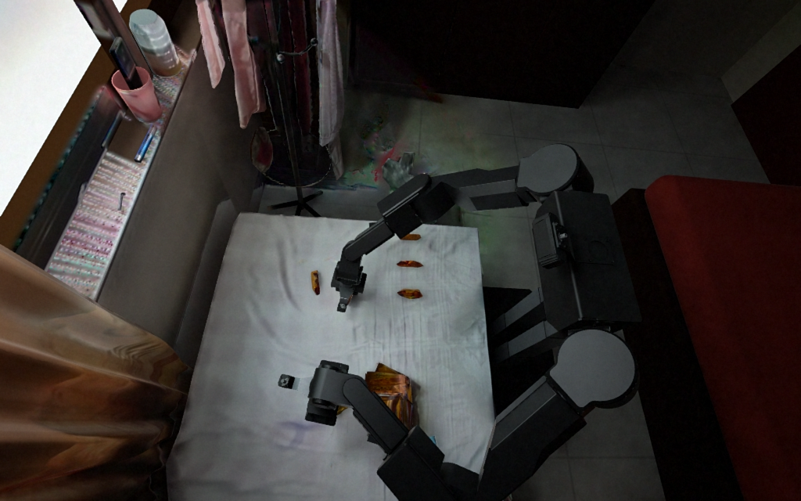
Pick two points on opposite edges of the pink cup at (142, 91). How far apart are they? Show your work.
True size ≈ 7.7 cm
Edges: (126, 103), (153, 85)
Size in the image = sqrt((153 - 126)^2 + (103 - 85)^2) = 32 px
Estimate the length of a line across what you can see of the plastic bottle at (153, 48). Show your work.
True size ≈ 8.1 cm
Edges: (143, 54), (171, 40)
Size in the image = sqrt((171 - 143)^2 + (54 - 40)^2) = 31 px
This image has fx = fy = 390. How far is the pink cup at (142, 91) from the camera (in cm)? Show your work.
Distance = focal length * true size / size in the image = 390 * 7.7 / 32 = 93.8 cm
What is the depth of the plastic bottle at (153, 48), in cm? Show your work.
Distance = focal length * true size / size in the image = 390 * 8.1 / 31 = 101.9 cm
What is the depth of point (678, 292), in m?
1.68
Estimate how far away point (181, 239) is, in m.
1.19
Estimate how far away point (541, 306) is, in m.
1.08
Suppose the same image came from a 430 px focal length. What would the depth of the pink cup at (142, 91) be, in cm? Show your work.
Distance = focal length * true size / size in the image = 430 * 7.7 / 32 = 103.5 cm
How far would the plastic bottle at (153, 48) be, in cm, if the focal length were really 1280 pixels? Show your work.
Distance = focal length * true size / size in the image = 1280 * 8.1 / 31 = 334.5 cm
